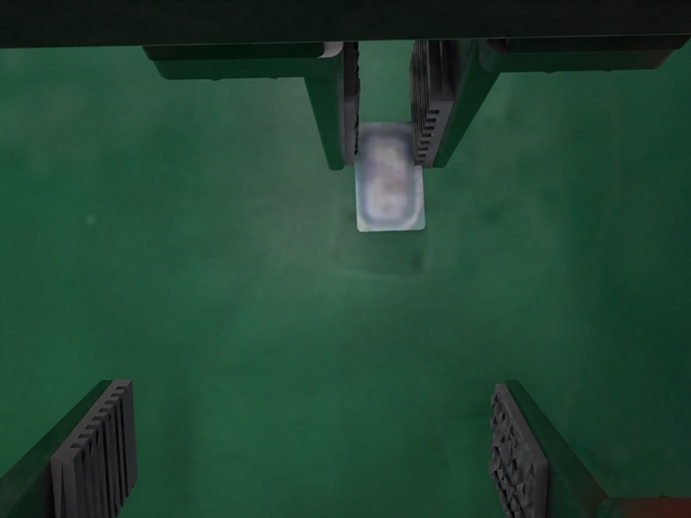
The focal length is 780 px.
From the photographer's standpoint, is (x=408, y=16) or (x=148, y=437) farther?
(x=148, y=437)

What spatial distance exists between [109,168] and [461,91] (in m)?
0.157

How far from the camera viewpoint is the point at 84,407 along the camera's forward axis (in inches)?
6.19

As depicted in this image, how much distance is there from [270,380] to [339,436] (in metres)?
0.029

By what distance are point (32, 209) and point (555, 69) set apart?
198 mm

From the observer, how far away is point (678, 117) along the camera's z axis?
256 mm

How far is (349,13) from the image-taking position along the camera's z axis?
86mm

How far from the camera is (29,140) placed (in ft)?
0.839

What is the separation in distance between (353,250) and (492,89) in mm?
70

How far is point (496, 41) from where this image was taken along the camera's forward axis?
10.3 centimetres

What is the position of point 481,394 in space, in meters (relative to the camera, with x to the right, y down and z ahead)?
(0.045, 0.044, 0.256)

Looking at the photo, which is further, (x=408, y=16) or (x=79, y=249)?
(x=79, y=249)

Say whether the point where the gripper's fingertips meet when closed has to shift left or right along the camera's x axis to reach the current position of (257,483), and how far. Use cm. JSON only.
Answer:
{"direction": "left", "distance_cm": 2.1}

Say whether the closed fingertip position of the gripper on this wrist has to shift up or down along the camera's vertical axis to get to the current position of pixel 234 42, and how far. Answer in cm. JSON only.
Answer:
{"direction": "up", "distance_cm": 6.4}

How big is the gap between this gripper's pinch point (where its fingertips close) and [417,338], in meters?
0.088

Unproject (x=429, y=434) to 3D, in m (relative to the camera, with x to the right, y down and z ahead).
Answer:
(0.028, 0.057, 0.256)

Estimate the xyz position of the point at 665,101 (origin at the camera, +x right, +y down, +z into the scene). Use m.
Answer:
(0.105, -0.052, 0.256)

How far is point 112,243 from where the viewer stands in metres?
0.256

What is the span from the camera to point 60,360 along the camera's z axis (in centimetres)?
25.6

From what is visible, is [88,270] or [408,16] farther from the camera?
[88,270]

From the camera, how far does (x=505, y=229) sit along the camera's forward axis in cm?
25.6

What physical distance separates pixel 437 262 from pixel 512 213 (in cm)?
2.9

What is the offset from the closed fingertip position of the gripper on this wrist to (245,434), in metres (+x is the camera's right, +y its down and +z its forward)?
(-0.025, 0.019, 0.081)

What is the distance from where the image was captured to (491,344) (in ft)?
0.841

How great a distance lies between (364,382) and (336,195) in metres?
0.062
